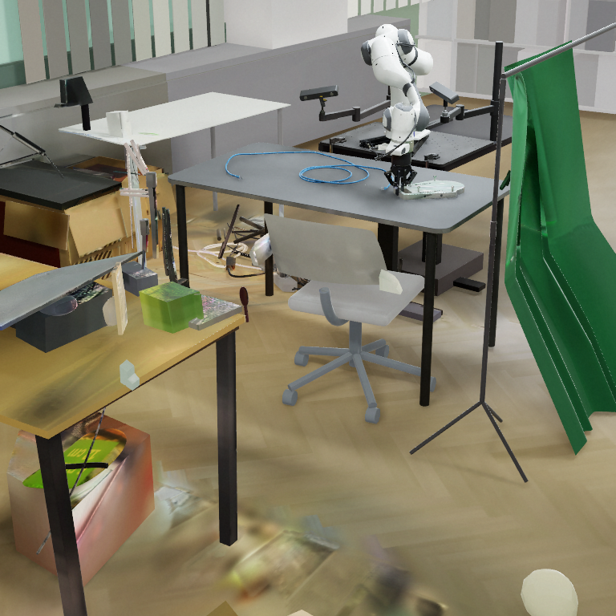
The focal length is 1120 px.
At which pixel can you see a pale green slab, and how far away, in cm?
(451, 190), 437.5 cm

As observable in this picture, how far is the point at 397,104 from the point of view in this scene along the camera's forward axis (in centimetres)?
425.8

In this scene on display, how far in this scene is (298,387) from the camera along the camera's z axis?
4381mm

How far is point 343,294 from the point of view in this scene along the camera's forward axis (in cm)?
427.3

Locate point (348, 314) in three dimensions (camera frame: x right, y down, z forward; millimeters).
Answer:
(151, 25, 4166)

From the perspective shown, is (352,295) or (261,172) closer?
(352,295)

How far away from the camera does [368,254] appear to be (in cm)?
391.9

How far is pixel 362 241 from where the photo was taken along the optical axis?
12.714 feet

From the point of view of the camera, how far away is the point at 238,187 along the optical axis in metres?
4.54

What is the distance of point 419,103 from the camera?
4.37 meters

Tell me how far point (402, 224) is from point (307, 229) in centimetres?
40.1

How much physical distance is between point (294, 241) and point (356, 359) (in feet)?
2.15

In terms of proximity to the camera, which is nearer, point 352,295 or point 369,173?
point 352,295

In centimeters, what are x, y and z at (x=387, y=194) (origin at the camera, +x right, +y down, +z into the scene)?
(31.4, -45.1, 443.1)

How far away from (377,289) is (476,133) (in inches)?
52.27

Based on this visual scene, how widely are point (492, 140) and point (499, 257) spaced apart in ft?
2.37

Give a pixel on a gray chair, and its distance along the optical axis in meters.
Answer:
[335,285], 4.364 meters

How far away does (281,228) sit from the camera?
4001 millimetres

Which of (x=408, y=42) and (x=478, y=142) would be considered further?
(x=478, y=142)
